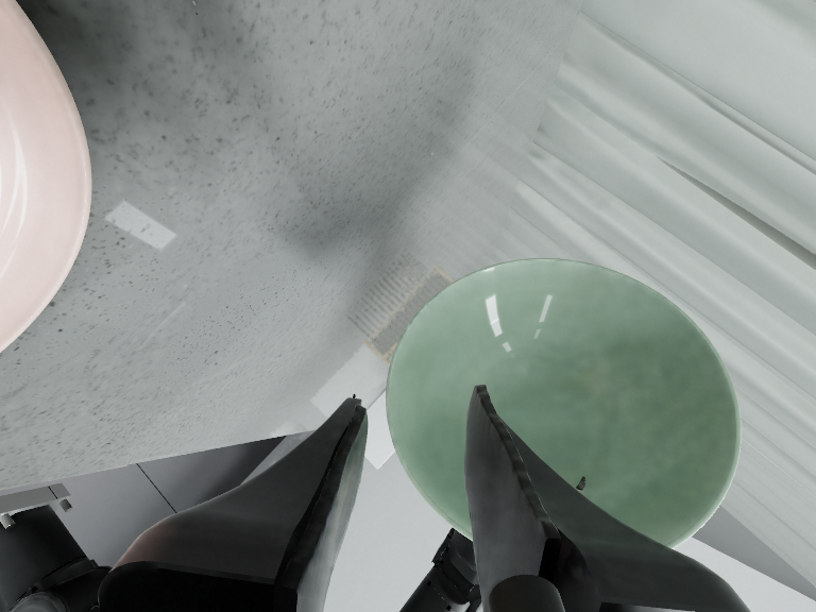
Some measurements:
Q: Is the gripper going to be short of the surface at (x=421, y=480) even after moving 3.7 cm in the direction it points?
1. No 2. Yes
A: 2. Yes
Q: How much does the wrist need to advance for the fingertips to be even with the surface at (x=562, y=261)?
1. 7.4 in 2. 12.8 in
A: 1. 7.4 in
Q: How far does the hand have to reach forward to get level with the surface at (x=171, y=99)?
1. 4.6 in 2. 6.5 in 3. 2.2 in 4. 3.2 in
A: 4. 3.2 in
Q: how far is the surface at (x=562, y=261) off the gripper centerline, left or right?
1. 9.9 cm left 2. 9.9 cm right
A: 2. 9.9 cm right
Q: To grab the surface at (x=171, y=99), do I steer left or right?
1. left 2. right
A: 1. left
